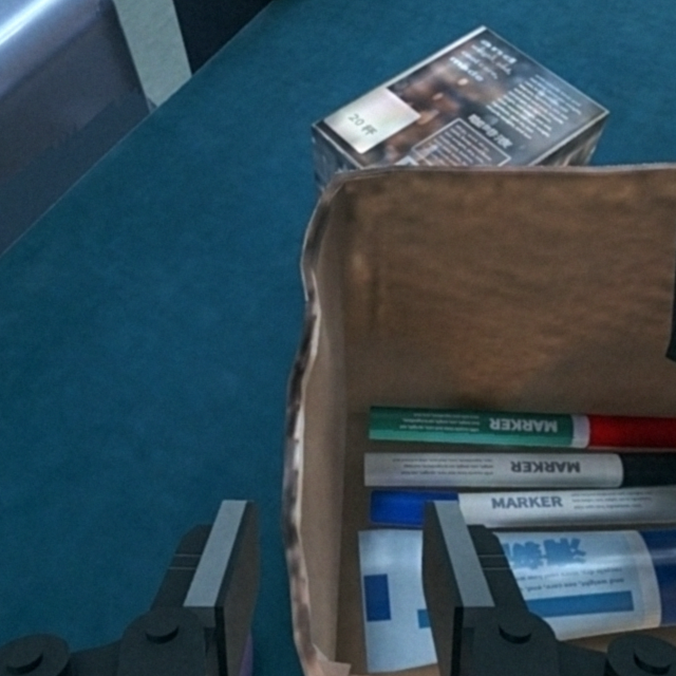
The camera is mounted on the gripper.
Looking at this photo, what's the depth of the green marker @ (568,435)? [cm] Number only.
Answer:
30.1
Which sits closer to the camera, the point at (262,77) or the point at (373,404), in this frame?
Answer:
point at (373,404)
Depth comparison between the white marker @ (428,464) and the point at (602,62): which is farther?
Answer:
point at (602,62)
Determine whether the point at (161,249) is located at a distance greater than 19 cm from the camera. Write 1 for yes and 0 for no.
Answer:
1
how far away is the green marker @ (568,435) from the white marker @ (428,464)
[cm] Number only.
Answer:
6.5
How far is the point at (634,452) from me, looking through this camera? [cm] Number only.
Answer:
29.7
